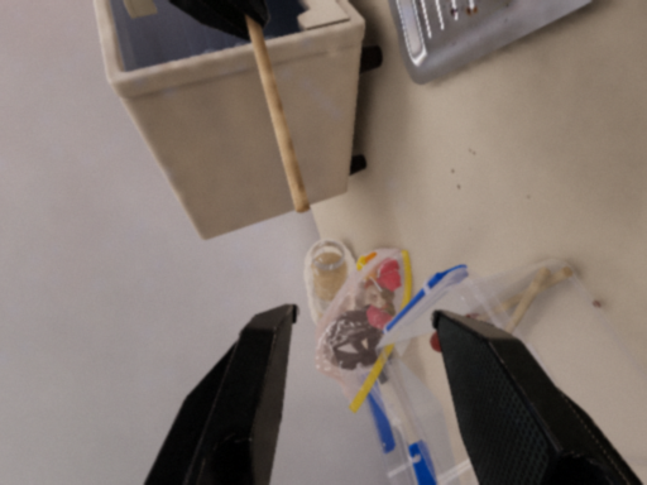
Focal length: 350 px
the clear zip bag located at (353, 353) distance to camera	40.0 centimeters
real distance the clear zip bag located at (353, 353) to the wooden skewer located at (283, 140)	32.2 centimeters
the wooden skewer located at (283, 140) z distance from camera	12.5 centimeters
